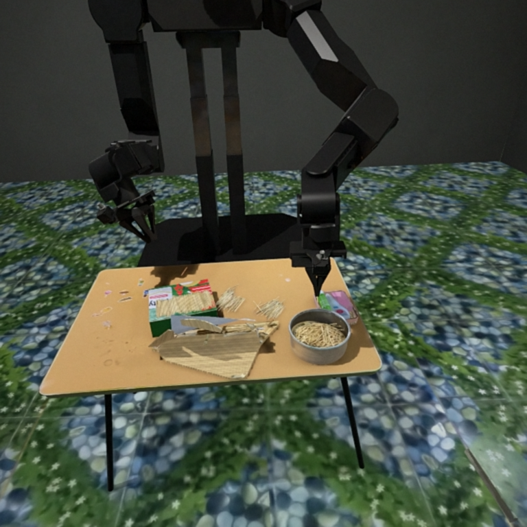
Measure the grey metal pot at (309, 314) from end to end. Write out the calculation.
Actual span ~ 10.9 cm
Edges: (290, 336), (349, 336)
Apparent span = 349 - 290 = 59 px
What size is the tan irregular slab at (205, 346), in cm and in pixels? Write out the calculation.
Actual span ~ 20.2 cm
Edges: (150, 344), (258, 349)
Apparent span = sqrt((258 - 150)**2 + (349 - 344)**2) = 108 px
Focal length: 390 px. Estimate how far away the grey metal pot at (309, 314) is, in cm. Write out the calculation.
Distance = focal length * actual span / apparent span = 390 * 10.9 / 59 = 72.1 cm
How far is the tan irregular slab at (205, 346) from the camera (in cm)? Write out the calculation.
Distance = focal length * actual span / apparent span = 390 * 20.2 / 108 = 72.9 cm
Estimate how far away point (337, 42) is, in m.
0.884
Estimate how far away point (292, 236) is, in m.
1.489
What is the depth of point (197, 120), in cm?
113.9
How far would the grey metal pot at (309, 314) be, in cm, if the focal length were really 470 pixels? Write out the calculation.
Distance = focal length * actual span / apparent span = 470 * 10.9 / 59 = 86.8 cm
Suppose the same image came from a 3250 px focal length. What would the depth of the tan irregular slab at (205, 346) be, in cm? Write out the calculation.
Distance = focal length * actual span / apparent span = 3250 * 20.2 / 108 = 607.9 cm
